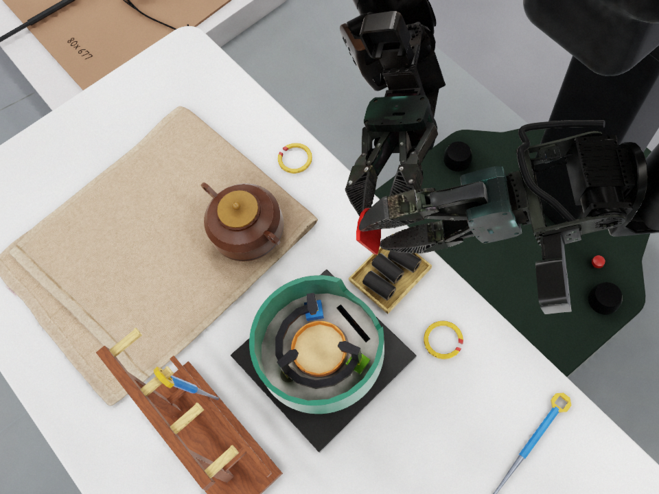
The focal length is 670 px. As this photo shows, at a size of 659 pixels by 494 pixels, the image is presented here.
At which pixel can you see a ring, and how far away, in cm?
(443, 357), 95.4 cm

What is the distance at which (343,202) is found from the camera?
1080 millimetres

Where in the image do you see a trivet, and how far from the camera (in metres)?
(279, 354), 0.906 metres

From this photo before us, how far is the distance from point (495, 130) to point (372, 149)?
129.2 centimetres

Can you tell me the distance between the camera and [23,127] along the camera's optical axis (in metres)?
2.18

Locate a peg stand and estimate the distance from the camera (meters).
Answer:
[209,456], 0.921 meters

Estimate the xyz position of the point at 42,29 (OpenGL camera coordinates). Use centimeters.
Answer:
(-91.5, 69.4, -219.9)

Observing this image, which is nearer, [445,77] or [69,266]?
[69,266]

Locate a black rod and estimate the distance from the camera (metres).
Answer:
[34,18], 2.184 metres

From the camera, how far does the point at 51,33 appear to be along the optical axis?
2.19 metres

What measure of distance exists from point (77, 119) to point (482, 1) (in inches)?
60.21

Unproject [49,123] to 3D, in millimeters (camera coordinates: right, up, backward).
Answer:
(-485, 214, -1194)

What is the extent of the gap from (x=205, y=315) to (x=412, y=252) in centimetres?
36.5

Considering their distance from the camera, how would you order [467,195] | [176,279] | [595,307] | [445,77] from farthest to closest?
[445,77], [595,307], [176,279], [467,195]

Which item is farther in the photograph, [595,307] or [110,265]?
[595,307]

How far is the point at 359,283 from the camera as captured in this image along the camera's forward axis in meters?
1.01

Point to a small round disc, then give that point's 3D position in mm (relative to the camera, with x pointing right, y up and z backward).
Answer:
[314,336], at (-21, -124, -933)

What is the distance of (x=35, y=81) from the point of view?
83.71 inches

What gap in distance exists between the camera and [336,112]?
6.886ft

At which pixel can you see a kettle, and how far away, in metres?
(235, 212), 0.993 metres

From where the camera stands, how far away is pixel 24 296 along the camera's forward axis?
1.05 m

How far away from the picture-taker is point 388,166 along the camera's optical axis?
6.575ft

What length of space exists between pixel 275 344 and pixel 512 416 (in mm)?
341
